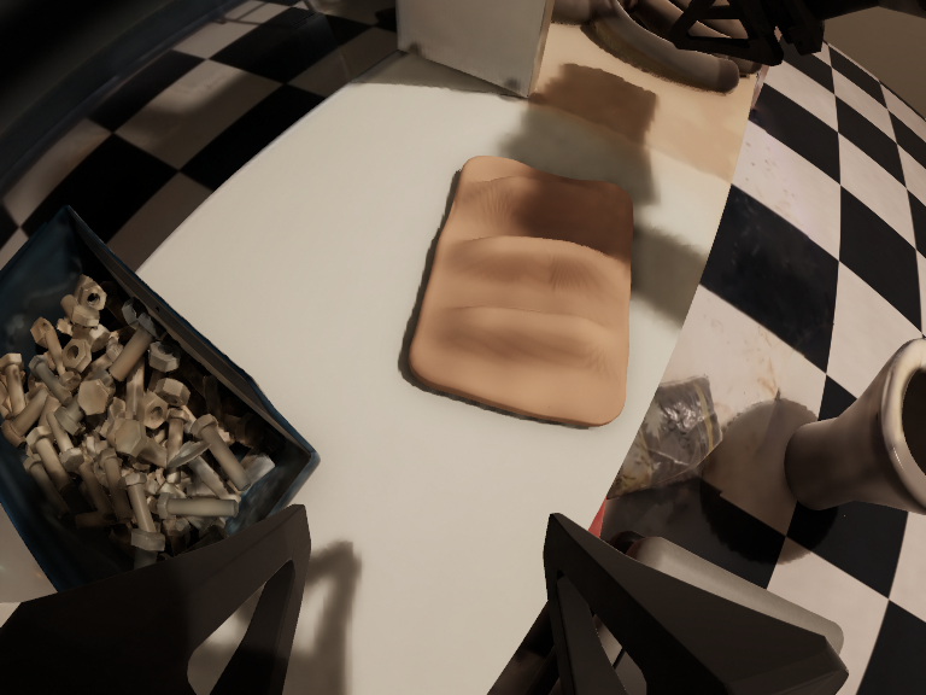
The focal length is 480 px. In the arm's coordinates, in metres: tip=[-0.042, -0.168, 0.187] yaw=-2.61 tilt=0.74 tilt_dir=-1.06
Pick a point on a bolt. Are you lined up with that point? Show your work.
Bolt: at (42, 364)
Spot straight below the gripper: (428, 541)
Gap right in the image ≈ -0.180 m
Gap up in the image ≈ 0.053 m
Image right, in the arm's axes = (cos(yaw), sin(yaw)) = (cos(-2.61), sin(-2.61)) = (-0.862, -0.507)
Image up, in the arm's axes = (-sin(yaw), cos(yaw)) = (0.507, -0.862)
Move = gap right × image right + gap up × image up = -0.180 × (-0.862, -0.507) + 0.053 × (0.507, -0.862) = (0.182, 0.046) m
New position = tip + move = (-0.042, -0.168) + (0.182, 0.046) = (0.140, -0.122) m
Distance to move = √(0.182² + 0.046²) = 0.188 m
Lined up (within 0.02 m)? 0.188 ≥ 0.02, so no
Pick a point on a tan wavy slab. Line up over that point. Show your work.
Tan wavy slab: at (532, 234)
Spot straight below the gripper: (428, 541)
Gap right in the image ≈ 0.050 m
Gap up in the image ≈ 0.154 m
Image right, in the arm's axes = (cos(yaw), sin(yaw)) = (cos(-2.61), sin(-2.61)) = (-0.862, -0.507)
Image up, in the arm's axes = (-sin(yaw), cos(yaw)) = (0.507, -0.862)
Move = gap right × image right + gap up × image up = 0.050 × (-0.862, -0.507) + 0.154 × (0.507, -0.862) = (0.035, -0.158) m
New position = tip + move = (-0.042, -0.168) + (0.035, -0.158) = (-0.007, -0.326) m
Distance to move = √(0.035² + (-0.158)²) = 0.162 m
Already lined up (within 0.02 m)? 0.162 ≥ 0.02, so no
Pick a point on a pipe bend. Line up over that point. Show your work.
Pipe bend: at (640, 51)
Spot straight below the gripper: (428, 541)
Gap right in the image ≈ 0.166 m
Gap up in the image ≈ 0.373 m
Image right, in the arm's axes = (cos(yaw), sin(yaw)) = (cos(-2.61), sin(-2.61)) = (-0.862, -0.507)
Image up, in the arm's axes = (-sin(yaw), cos(yaw)) = (0.507, -0.862)
Move = gap right × image right + gap up × image up = 0.166 × (-0.862, -0.507) + 0.373 × (0.507, -0.862) = (0.046, -0.406) m
New position = tip + move = (-0.042, -0.168) + (0.046, -0.406) = (0.004, -0.574) m
Distance to move = √(0.046² + (-0.406)²) = 0.409 m
Already lined up (within 0.02 m)? 0.409 ≥ 0.02, so no
